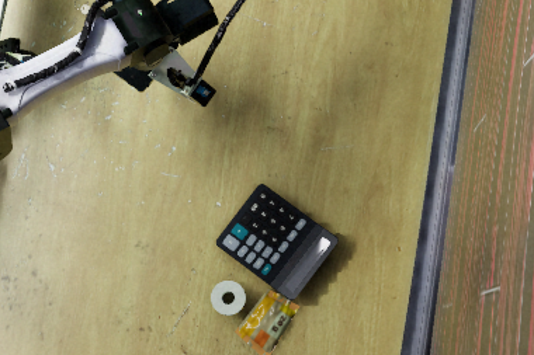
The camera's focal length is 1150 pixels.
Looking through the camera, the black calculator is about 6 feet away.
